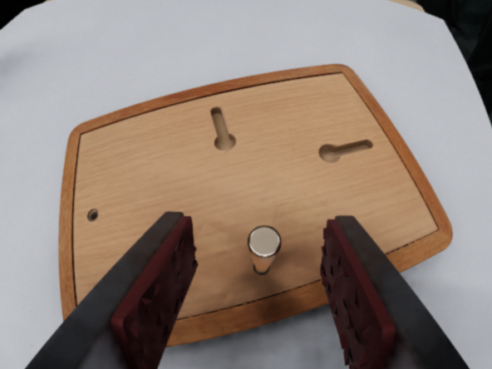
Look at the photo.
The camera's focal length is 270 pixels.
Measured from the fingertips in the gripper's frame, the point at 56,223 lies 4.6 inches to the left, 0.8 inches down and 1.9 inches forward.
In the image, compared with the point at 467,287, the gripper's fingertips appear higher.
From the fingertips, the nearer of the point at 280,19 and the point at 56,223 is the point at 56,223.
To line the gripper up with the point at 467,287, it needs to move 4.2 inches to the right.
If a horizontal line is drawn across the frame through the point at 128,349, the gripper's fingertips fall above it.
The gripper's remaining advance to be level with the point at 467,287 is 1.1 inches.
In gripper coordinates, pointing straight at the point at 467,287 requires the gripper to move down.
